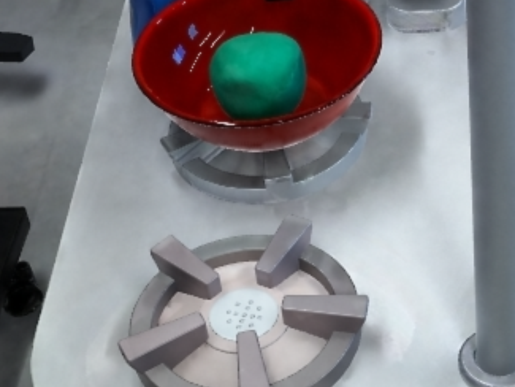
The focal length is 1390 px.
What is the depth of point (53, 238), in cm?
149.2
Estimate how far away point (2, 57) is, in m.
1.668
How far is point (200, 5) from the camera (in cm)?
93.0
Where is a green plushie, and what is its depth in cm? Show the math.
Position in the image: (271, 89)
Opposite edges: (210, 83), (305, 67)
Size in pixels = √((305 - 210)² + (83 - 67)²) = 96 px
Real size ≈ 6.0 cm
Distance = focal length · real size / size in pixels = 1390 · 6.0 / 96 = 86.9 cm
